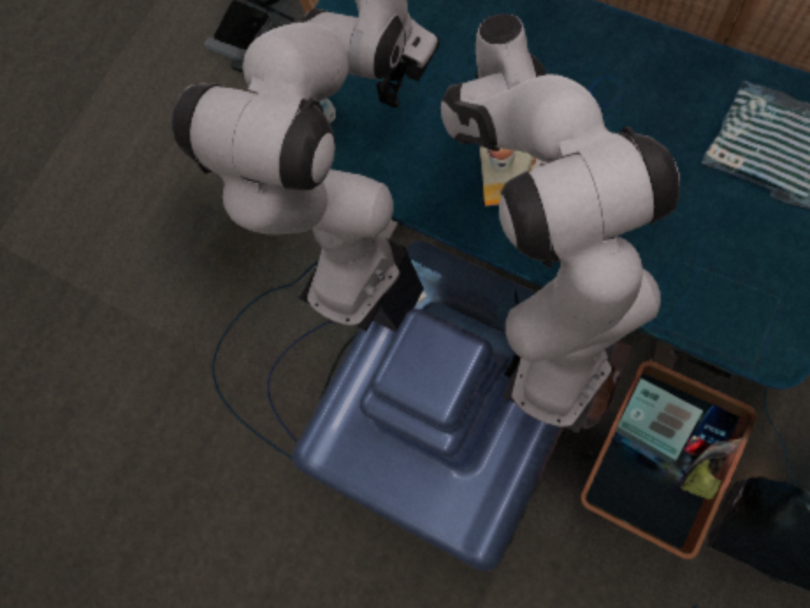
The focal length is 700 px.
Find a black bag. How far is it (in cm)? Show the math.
Position in the image: (751, 513)
Opposite edges: (764, 573), (806, 491)
Apparent size = √((806 - 764)² + (573 - 491)²) = 92 px
True size ≈ 23.6 cm
Distance = focal length × true size / apparent size = 700 × 23.6 / 92 = 179.6 cm
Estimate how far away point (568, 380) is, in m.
1.35
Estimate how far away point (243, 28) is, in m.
2.64
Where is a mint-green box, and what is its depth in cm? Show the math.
Position in the image: (666, 419)
Opposite edges: (627, 405), (688, 438)
Apparent size = √((688 - 627)² + (438 - 405)²) = 69 px
True size ≈ 16.8 cm
Distance = focal length × true size / apparent size = 700 × 16.8 / 69 = 170.4 cm
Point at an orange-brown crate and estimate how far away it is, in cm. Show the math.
Position in the image: (650, 498)
Opposite edges: (634, 534), (702, 385)
Apparent size = √((702 - 634)² + (534 - 385)²) = 164 px
True size ≈ 42.1 cm
Distance = focal length × true size / apparent size = 700 × 42.1 / 164 = 179.7 cm
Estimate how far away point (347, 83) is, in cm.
171.0
